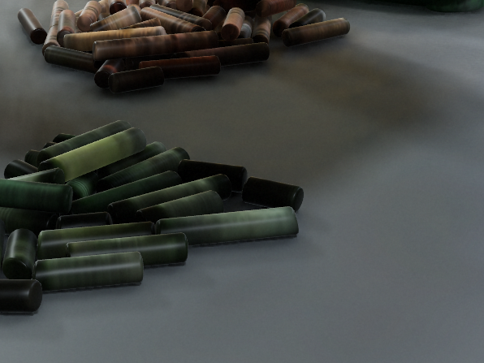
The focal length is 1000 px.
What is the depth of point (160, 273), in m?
0.266
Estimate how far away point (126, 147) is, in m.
0.315
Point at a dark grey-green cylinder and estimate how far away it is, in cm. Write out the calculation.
Pixel: (119, 270)
Edge pixels: (32, 276), (143, 266)
Apparent size = sqrt((143 - 32)^2 + (276 - 266)^2) = 111 px
Actual size: about 2.8 cm
Distance from the camera = focal length * actual size / apparent size = 1000 * 2.8 / 111 = 25.2 cm
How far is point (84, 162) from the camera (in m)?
0.304
